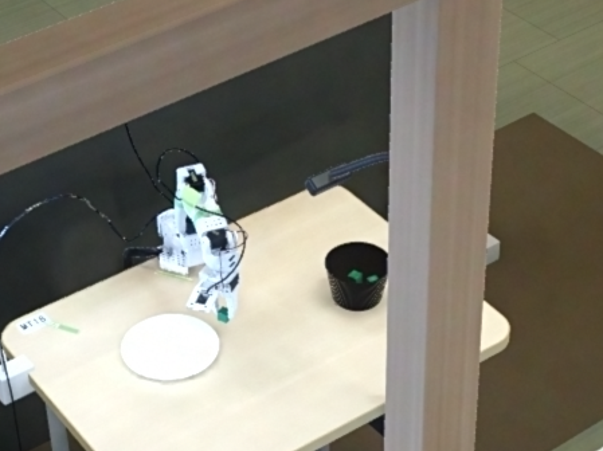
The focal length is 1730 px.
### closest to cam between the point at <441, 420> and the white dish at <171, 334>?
Should be the point at <441, 420>.

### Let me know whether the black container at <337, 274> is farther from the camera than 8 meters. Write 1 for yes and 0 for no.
0

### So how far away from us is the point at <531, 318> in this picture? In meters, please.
The point at <531, 318> sits about 4.37 meters away.

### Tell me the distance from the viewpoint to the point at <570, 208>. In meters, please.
Maybe 4.74 meters.

